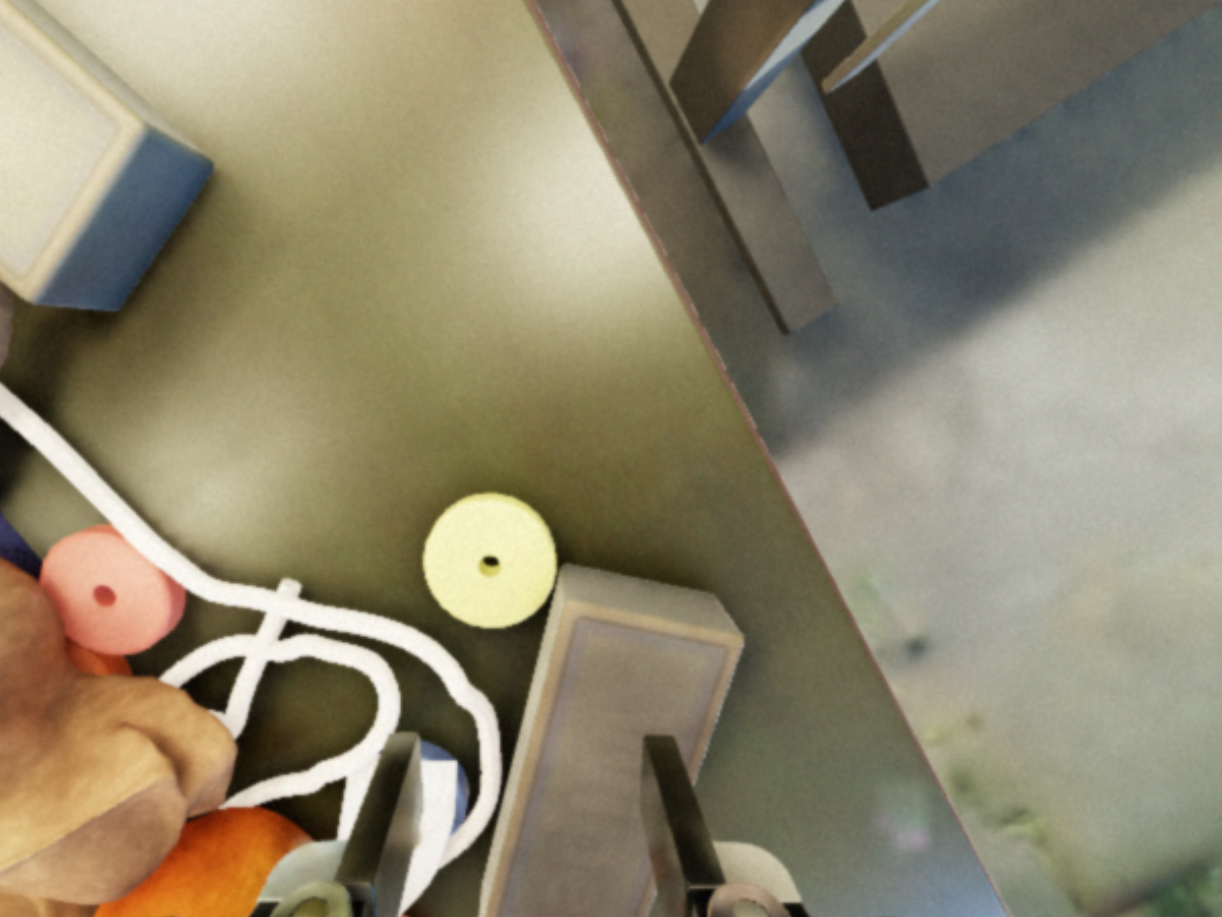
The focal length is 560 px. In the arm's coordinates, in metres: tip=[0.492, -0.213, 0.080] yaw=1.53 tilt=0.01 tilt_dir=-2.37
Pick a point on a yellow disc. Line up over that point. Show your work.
Yellow disc: pixel (503, 533)
Spot straight below the gripper: (533, 654)
Gap right in the picture ≈ -0.009 m
Gap up in the picture ≈ 0.044 m
Picture right, in the arm's axes = (cos(yaw), sin(yaw)) = (cos(1.53), sin(1.53)) = (0.041, 0.999)
Picture up, in the arm's axes = (-sin(yaw), cos(yaw)) = (-0.999, 0.041)
Move = gap right · picture right + gap up · picture up = -0.009 · (0.041, 0.999) + 0.044 · (-0.999, 0.041) = (-0.044, -0.007) m
Target = tip + move = (0.492, -0.213) + (-0.044, -0.007) = (0.448, -0.220) m
Distance to move = √((-0.044)² + (-0.007)²) = 0.045 m
Lined up to begin with (within 0.02 m)? 0.045 ≥ 0.02, so no
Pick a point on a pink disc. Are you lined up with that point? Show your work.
Pink disc: pixel (112, 578)
Spot straight below the gripper: (533, 654)
Gap right in the picture ≈ -0.122 m
Gap up in the picture ≈ 0.029 m
Picture right, in the arm's axes = (cos(yaw), sin(yaw)) = (cos(1.53), sin(1.53)) = (0.041, 0.999)
Picture up, in the arm's axes = (-sin(yaw), cos(yaw)) = (-0.999, 0.041)
Move = gap right · picture right + gap up · picture up = -0.122 · (0.041, 0.999) + 0.029 · (-0.999, 0.041) = (-0.034, -0.121) m
Target = tip + move = (0.492, -0.213) + (-0.034, -0.121) = (0.458, -0.334) m
Distance to move = √((-0.034)² + (-0.121)²) = 0.126 m
Lined up (within 0.02 m)? 0.126 ≥ 0.02, so no
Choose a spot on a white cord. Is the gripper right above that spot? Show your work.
White cord: pixel (491, 777)
Spot straight below the gripper: (533, 654)
Gap right in the picture ≈ -0.013 m
Gap up in the picture ≈ -0.038 m
Picture right, in the arm's axes = (cos(yaw), sin(yaw)) = (cos(1.53), sin(1.53)) = (0.041, 0.999)
Picture up, in the arm's axes = (-sin(yaw), cos(yaw)) = (-0.999, 0.041)
Move = gap right · picture right + gap up · picture up = -0.013 · (0.041, 0.999) + (-0.038) · (-0.999, 0.041) = (0.037, -0.015) m
Target = tip + move = (0.492, -0.213) + (0.037, -0.015) = (0.529, -0.228) m
Distance to move = √(0.037² + (-0.015)²) = 0.040 m
Lined up (within 0.02 m)? 0.040 ≥ 0.02, so no
